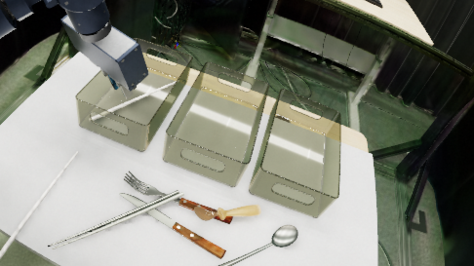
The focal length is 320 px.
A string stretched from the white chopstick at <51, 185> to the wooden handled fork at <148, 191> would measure 172mm.
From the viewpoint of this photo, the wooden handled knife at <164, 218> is 514mm away.
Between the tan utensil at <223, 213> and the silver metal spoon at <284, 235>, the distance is 119mm.
